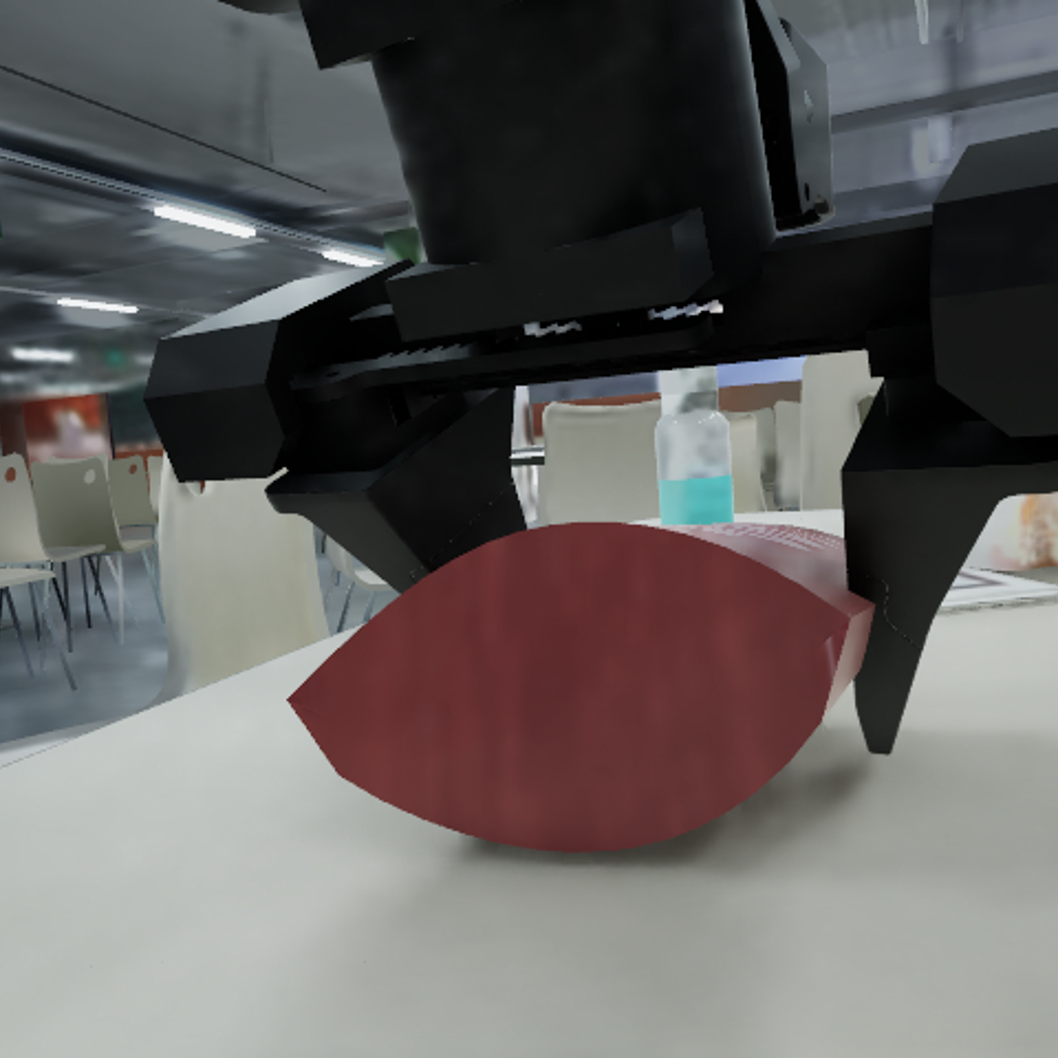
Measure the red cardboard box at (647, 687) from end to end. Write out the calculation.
Physical size ~ 8.5 cm
Opposite edges: (298, 687), (845, 687)
Size in pixels = 845 - 298 = 547 px
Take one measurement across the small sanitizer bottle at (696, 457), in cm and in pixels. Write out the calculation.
Physical size ~ 3.7 cm
Opposite edges: (657, 461), (731, 455)
Size in pixels = sqrt((731 - 657)**2 + (461 - 455)**2) = 74 px
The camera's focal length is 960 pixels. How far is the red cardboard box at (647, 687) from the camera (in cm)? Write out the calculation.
Distance = focal length * physical size / size in pixels = 960 * 8.5 / 547 = 14.9 cm
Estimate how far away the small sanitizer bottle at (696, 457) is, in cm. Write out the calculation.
Distance = focal length * physical size / size in pixels = 960 * 3.7 / 74 = 48.0 cm
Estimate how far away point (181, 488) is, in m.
1.43
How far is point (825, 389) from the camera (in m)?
0.82
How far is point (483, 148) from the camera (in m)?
0.13
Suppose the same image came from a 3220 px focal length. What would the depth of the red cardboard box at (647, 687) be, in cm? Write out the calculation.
Distance = focal length * physical size / size in pixels = 3220 * 8.5 / 547 = 50.0 cm
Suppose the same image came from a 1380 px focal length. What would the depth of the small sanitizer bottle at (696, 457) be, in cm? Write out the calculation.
Distance = focal length * physical size / size in pixels = 1380 * 3.7 / 74 = 69.0 cm
